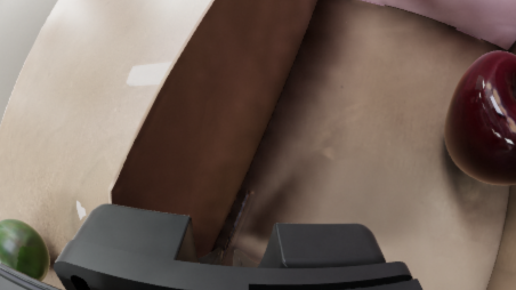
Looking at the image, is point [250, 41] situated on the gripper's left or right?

right

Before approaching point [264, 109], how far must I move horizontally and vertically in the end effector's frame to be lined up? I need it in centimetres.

right by 2.1, up by 6.8

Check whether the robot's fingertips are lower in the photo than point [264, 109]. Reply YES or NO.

YES

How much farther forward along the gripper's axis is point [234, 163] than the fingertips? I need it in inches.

1.2

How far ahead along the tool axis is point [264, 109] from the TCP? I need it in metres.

0.061

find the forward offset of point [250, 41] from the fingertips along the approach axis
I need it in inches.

1.2

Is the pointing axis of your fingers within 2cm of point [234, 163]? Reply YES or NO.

NO

